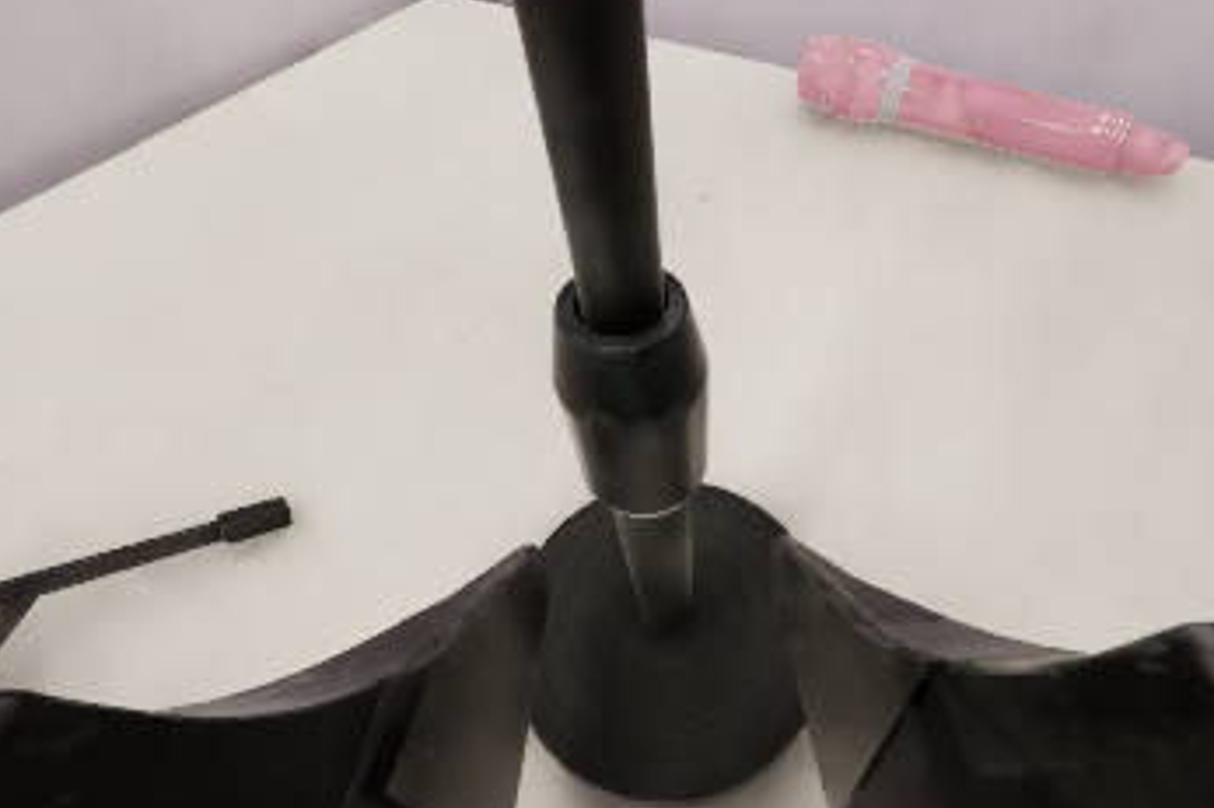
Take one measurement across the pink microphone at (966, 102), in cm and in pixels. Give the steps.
Actual size ≈ 23.3 cm
Edges: (801, 66), (1189, 151)
Apparent size = sqrt((1189 - 801)^2 + (151 - 66)^2) = 397 px
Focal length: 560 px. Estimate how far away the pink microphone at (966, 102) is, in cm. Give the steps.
Depth = focal length * actual size / apparent size = 560 * 23.3 / 397 = 32.9 cm
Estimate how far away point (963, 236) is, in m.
0.324
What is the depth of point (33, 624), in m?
0.210
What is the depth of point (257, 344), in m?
0.287
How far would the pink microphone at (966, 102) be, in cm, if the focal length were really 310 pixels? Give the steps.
Depth = focal length * actual size / apparent size = 310 * 23.3 / 397 = 18.2 cm
